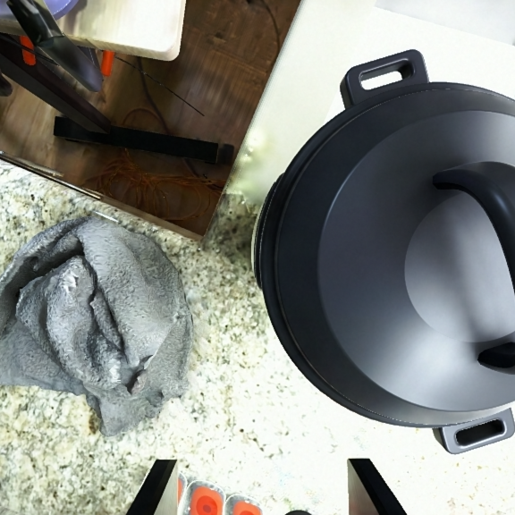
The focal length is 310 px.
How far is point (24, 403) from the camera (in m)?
0.45
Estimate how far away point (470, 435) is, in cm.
26.5
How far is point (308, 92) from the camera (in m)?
0.43
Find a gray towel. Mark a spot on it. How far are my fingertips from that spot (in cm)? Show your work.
Where the fingertips would meet: pixel (262, 480), depth ≈ 11.0 cm
Gray towel: pixel (80, 303), depth ≈ 37.0 cm
Ahead = object depth − fingertip depth = 37.0 − 11.0 = 26.0 cm
Right of the fingertips ≈ -21.1 cm
Down from the fingertips ≈ -2.4 cm
Total distance = √(ahead² + right² + down²) = √(26.0² + (-21.1)² + (-2.4)²) = 33.6 cm
